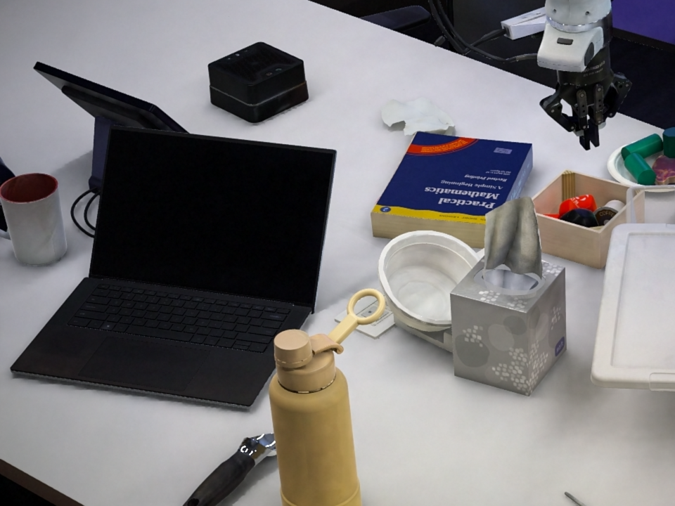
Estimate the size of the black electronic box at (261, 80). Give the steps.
True size ≈ 17.1 cm
Edges: (210, 103), (303, 62)
Apparent size = √((303 − 210)² + (103 − 62)²) = 102 px
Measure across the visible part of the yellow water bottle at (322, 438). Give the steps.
True size ≈ 8.8 cm
Edges: (275, 444), (352, 435)
Apparent size = √((352 − 275)² + (444 − 435)²) = 78 px
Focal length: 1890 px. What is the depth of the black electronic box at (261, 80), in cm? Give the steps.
Depth = focal length × true size / apparent size = 1890 × 17.1 / 102 = 316.9 cm
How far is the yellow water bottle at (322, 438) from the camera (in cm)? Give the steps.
Depth = focal length × true size / apparent size = 1890 × 8.8 / 78 = 213.2 cm
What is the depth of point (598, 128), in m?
2.623
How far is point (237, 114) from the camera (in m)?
3.063
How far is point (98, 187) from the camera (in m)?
2.867
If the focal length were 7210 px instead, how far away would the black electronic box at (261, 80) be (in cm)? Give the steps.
Depth = focal length × true size / apparent size = 7210 × 17.1 / 102 = 1208.7 cm
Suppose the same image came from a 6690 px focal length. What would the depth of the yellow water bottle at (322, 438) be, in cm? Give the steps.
Depth = focal length × true size / apparent size = 6690 × 8.8 / 78 = 754.8 cm
